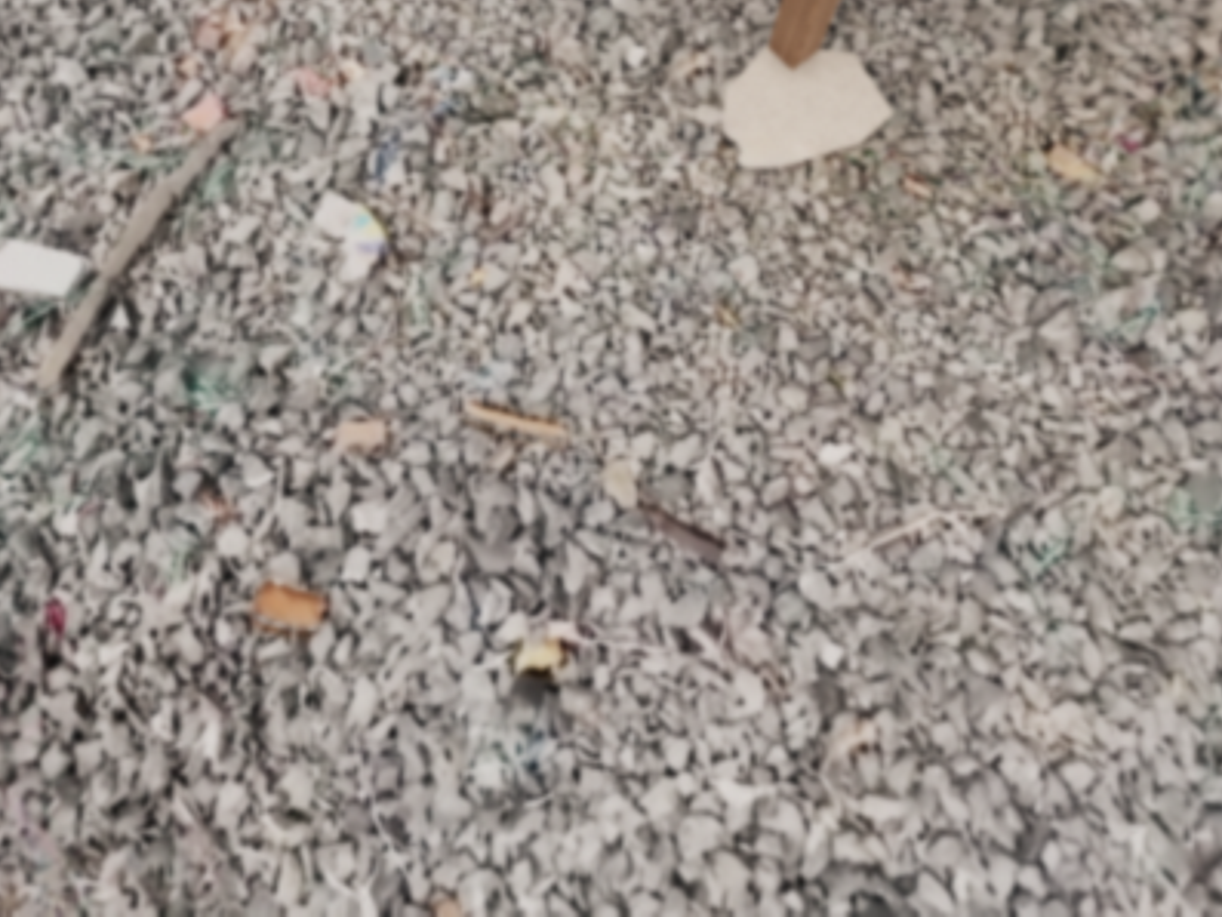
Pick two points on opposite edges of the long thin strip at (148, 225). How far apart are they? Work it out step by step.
Real size ≈ 28.7 cm
Edges: (37, 381), (222, 123)
Size in pixels = √((222 - 37)² + (381 - 123)²) = 317 px
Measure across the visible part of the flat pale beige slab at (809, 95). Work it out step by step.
Real size ≈ 14.4 cm
Edges: (723, 122), (868, 77)
Size in pixels = √((868 - 723)² + (122 - 77)²) = 152 px
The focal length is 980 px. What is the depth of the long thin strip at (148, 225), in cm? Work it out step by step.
Depth = focal length · real size / size in pixels = 980 · 28.7 / 317 = 88.7 cm
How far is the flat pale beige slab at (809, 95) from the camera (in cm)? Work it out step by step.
Depth = focal length · real size / size in pixels = 980 · 14.4 / 152 = 92.8 cm
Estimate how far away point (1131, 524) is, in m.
0.817
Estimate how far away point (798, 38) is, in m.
0.863
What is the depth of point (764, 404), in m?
0.842
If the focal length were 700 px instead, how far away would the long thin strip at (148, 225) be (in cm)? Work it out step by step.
Depth = focal length · real size / size in pixels = 700 · 28.7 / 317 = 63.4 cm
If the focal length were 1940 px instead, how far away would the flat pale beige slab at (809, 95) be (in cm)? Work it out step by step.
Depth = focal length · real size / size in pixels = 1940 · 14.4 / 152 = 183.8 cm
